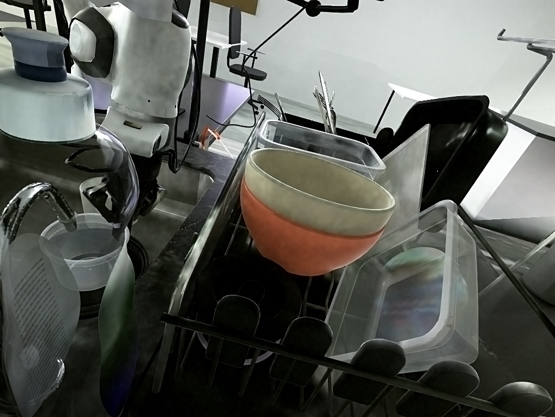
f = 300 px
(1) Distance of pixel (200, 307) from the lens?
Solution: 222 mm
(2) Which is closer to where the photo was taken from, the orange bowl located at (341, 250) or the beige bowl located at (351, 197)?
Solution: the orange bowl
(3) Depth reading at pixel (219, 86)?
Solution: 1684 mm
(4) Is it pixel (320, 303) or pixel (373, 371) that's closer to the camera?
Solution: pixel (373, 371)
